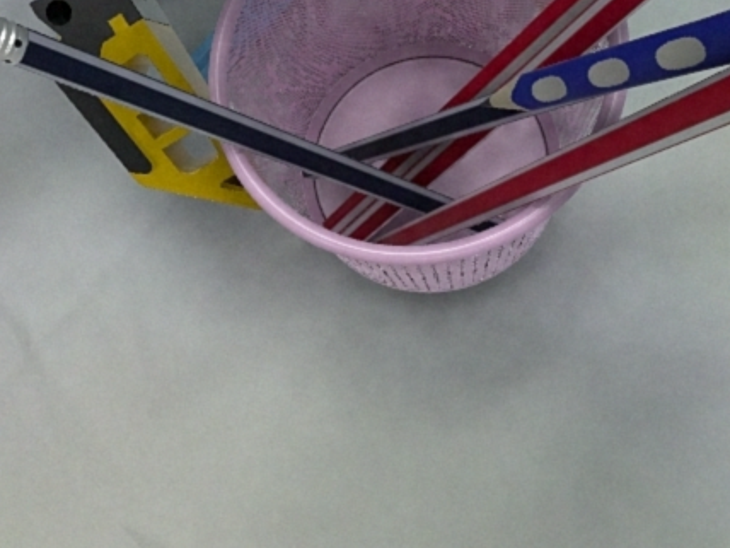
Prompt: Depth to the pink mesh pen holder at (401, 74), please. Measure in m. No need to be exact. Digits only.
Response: 0.28

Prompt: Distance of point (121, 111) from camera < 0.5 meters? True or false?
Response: True

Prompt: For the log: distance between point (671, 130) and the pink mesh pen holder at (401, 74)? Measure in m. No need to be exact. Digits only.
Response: 0.16

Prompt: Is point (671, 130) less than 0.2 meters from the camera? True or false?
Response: True

